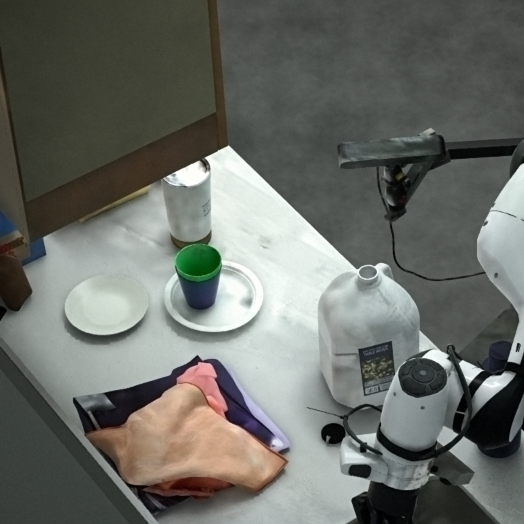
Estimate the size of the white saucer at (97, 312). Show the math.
Real size ≈ 14.2 cm
Edge pixels: (64, 305), (147, 305)
Size in the image = 147 − 64 = 83 px
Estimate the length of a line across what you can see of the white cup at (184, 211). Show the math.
Real size ≈ 7.8 cm
Edge pixels: (167, 214), (211, 207)
Size in the image = √((211 − 167)² + (214 − 207)²) = 45 px
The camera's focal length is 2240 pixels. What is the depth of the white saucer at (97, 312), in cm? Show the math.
Depth = focal length × real size ÷ size in the image = 2240 × 14.2 ÷ 83 = 383.2 cm
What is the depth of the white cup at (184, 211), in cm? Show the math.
Depth = focal length × real size ÷ size in the image = 2240 × 7.8 ÷ 45 = 388.3 cm
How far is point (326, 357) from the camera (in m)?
3.67
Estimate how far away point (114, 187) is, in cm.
331.8
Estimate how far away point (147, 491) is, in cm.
354.7
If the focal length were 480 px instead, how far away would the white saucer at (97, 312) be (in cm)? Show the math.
Depth = focal length × real size ÷ size in the image = 480 × 14.2 ÷ 83 = 82.1 cm
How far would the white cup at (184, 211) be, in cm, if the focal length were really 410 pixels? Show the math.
Depth = focal length × real size ÷ size in the image = 410 × 7.8 ÷ 45 = 71.1 cm
